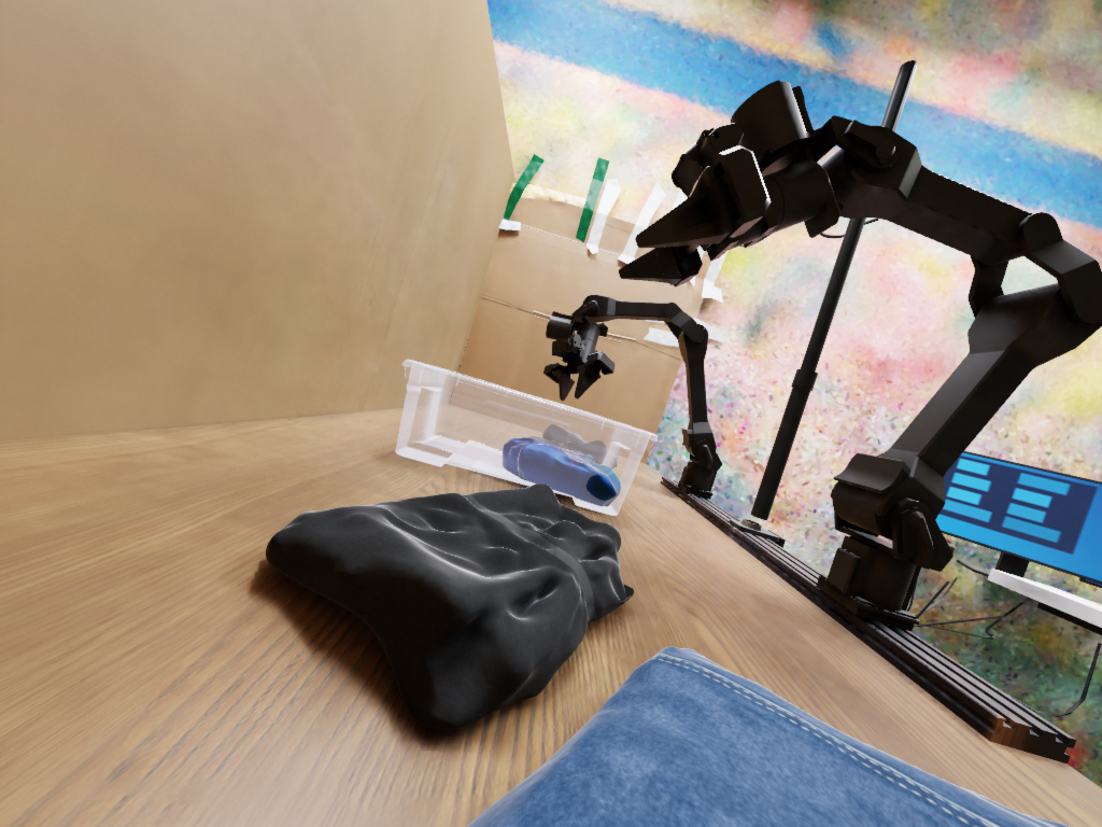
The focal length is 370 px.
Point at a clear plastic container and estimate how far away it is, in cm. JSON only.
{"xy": [559, 443], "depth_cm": 54.6}
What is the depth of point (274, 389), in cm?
51.5
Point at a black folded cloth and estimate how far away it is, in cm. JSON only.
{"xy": [429, 594], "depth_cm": 16.5}
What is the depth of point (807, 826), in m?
0.106
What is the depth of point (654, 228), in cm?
34.8
